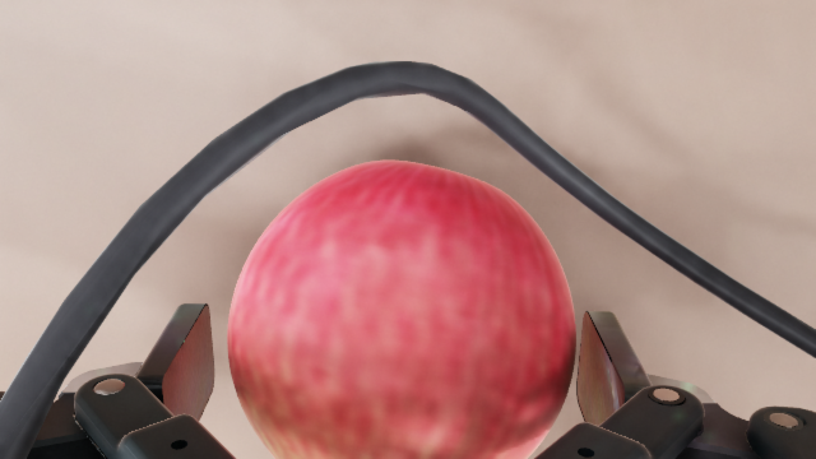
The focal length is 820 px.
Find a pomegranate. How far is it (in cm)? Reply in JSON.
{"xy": [463, 307], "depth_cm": 15.2}
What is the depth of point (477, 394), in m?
0.152
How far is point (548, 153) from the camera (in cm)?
15.6
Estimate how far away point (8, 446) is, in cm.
8.7
